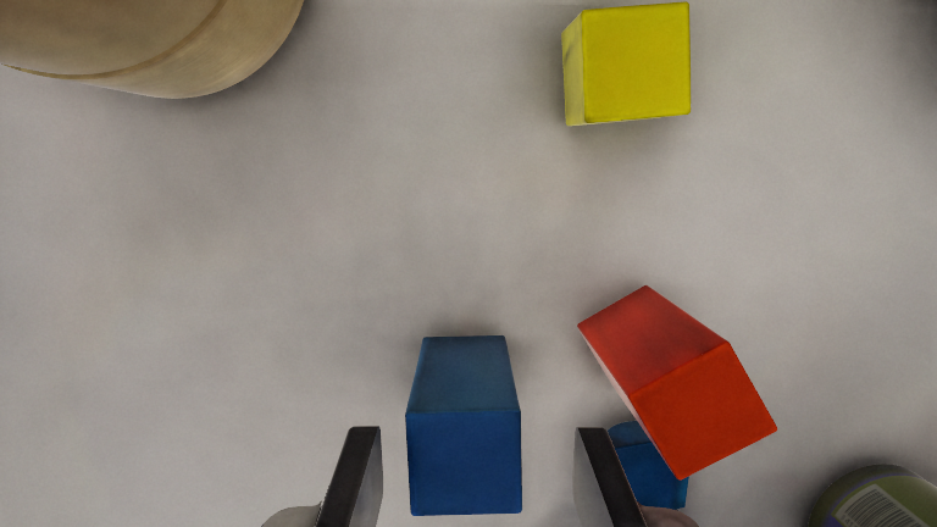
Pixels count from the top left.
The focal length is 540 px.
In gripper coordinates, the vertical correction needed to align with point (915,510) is 1.7 inches down.
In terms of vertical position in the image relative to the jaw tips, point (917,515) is further down.
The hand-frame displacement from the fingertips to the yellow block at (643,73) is 1.8 inches right, 3.8 inches up and 1.3 inches forward.
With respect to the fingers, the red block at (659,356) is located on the right.
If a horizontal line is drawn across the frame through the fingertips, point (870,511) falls below it.
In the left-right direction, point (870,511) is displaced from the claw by 5.5 inches right.
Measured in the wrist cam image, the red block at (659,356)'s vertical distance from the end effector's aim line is 0.9 inches up.
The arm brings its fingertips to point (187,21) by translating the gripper 2.6 inches left, 4.2 inches up and 0.3 inches forward.
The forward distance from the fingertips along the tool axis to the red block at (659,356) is 0.3 inches.
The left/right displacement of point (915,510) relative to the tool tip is 5.8 inches right.
